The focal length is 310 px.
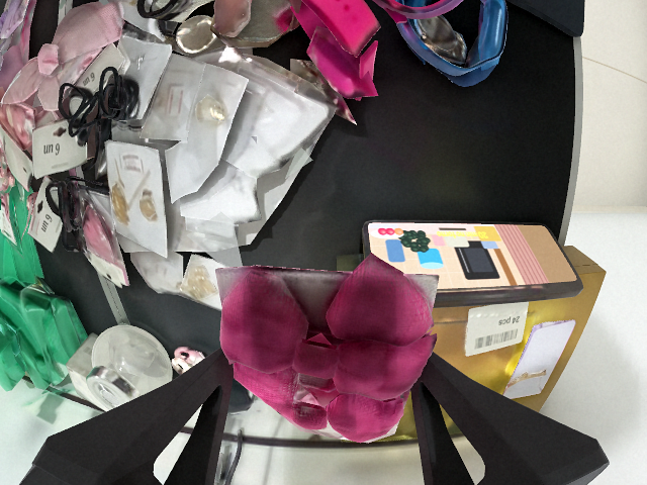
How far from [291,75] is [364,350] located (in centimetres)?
16.7

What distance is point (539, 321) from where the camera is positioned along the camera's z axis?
0.193 m

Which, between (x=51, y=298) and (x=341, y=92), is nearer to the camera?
(x=341, y=92)

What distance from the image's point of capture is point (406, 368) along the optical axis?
0.285 ft

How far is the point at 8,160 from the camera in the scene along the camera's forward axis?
181 millimetres

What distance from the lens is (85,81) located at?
162mm

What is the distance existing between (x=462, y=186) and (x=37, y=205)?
14.93 inches

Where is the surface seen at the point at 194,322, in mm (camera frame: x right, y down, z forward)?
(-125, 78, 272)

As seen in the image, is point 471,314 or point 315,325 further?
point 471,314

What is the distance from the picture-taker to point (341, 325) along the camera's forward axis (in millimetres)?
87

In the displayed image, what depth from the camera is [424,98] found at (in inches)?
7.30

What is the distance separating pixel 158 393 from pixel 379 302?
0.065 m

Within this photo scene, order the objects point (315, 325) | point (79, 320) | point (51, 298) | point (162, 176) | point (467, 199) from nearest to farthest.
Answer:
1. point (315, 325)
2. point (162, 176)
3. point (467, 199)
4. point (51, 298)
5. point (79, 320)

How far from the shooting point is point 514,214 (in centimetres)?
21.4

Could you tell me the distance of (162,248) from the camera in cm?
21.3

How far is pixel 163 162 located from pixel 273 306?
151 mm

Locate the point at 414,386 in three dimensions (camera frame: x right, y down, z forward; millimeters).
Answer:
(33, 52, 99)

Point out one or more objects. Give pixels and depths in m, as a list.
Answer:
- clear round jar [142, 369]: 0.234 m
- earring packet [207, 113]: 0.154 m
- hair tie card [66, 132]: 0.169 m
- magenta bows [284, 343]: 0.089 m
- flat plastic packet [181, 87]: 0.156 m
